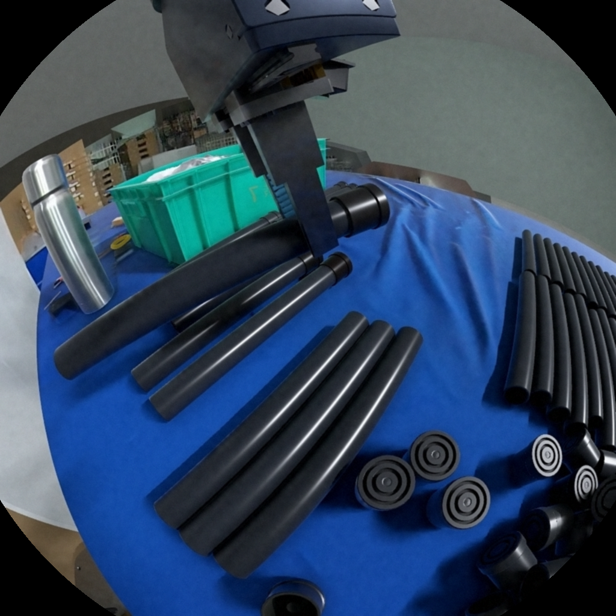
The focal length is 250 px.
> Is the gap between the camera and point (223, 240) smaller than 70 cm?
Yes.
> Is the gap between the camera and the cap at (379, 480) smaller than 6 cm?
No.
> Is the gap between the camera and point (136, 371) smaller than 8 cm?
No.
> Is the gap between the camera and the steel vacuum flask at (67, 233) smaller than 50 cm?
Yes.
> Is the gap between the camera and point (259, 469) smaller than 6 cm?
No.
